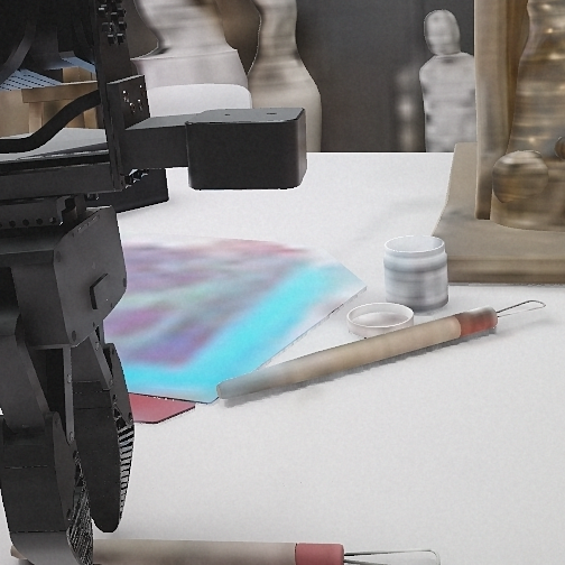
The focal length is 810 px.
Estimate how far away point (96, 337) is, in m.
0.40
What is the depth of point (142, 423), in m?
0.55
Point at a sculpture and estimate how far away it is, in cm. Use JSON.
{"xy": [529, 154], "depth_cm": 81.8}
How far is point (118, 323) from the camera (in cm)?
72.7
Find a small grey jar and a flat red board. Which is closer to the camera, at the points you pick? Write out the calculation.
Small grey jar: pixel (410, 266), depth ≈ 68.6 cm
Flat red board: pixel (144, 413), depth ≈ 55.6 cm
Depths: 55.6 < 68.6
Closer to the camera: flat red board
